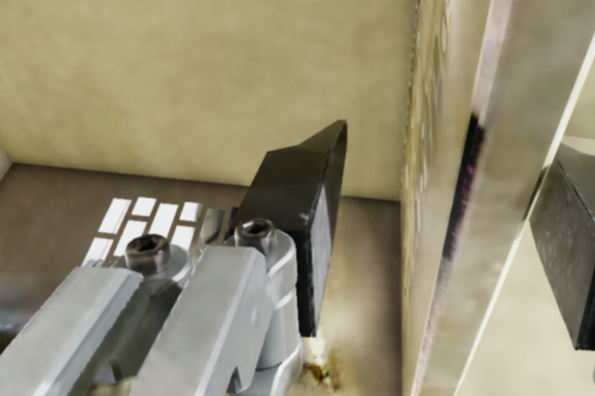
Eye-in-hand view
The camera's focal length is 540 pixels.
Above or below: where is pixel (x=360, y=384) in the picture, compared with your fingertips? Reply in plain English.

In the picture, pixel (x=360, y=384) is below the fingertips.

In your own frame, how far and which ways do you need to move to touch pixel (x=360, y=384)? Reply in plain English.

In gripper coordinates, the offset from the fingertips to pixel (x=360, y=384) is 2.2 cm left, 17.9 cm down and 7.8 cm forward.

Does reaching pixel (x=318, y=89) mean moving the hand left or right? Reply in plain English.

Relative to the end effector, pixel (x=318, y=89) falls on the left.

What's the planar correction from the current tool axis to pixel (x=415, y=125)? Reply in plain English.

Aligning the claw with pixel (x=415, y=125) in the gripper frame takes 0.1 cm right and 3.7 cm down.

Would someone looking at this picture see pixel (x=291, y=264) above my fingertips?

No.

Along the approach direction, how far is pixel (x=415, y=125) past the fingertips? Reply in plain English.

The approach depth from the fingertips to pixel (x=415, y=125) is about 9.3 cm.

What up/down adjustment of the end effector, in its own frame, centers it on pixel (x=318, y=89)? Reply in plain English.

The gripper's vertical error to pixel (x=318, y=89), expressed in its own frame, is 3.9 cm down.

